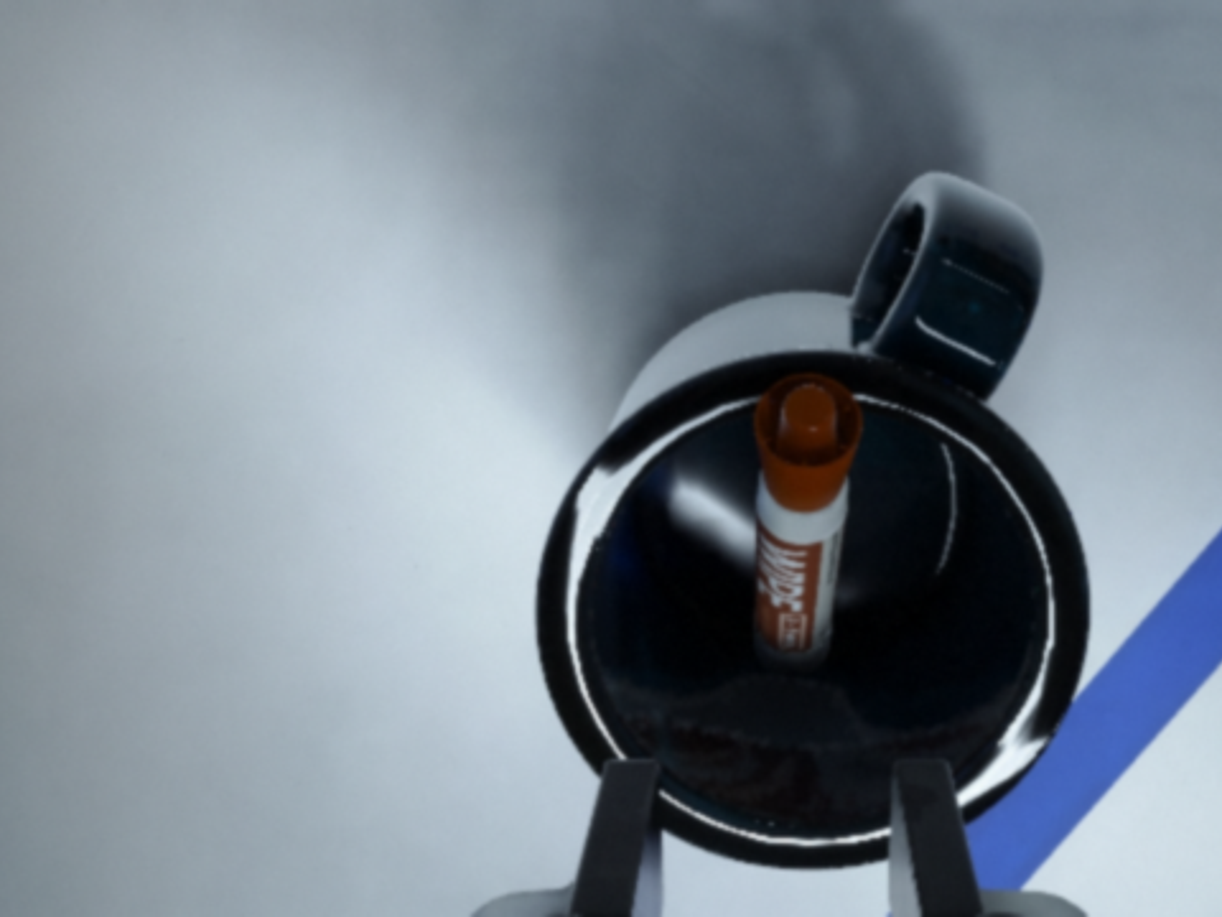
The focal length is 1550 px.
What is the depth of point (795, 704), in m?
0.353
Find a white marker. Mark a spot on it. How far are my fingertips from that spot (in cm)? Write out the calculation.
Where the fingertips would meet: pixel (776, 826), depth ≈ 20.4 cm
White marker: pixel (803, 564), depth ≈ 30.3 cm
Forward = object depth - fingertip depth = 30.3 - 20.4 = 9.9 cm
Right of the fingertips ≈ 0.6 cm
Down from the fingertips ≈ -2.8 cm
Straight-line distance = √(forward² + right² + down²) = √(9.9² + 0.6² + (-2.8)²) = 10.3 cm
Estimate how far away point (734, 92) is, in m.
0.354
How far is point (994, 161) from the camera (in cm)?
35.9
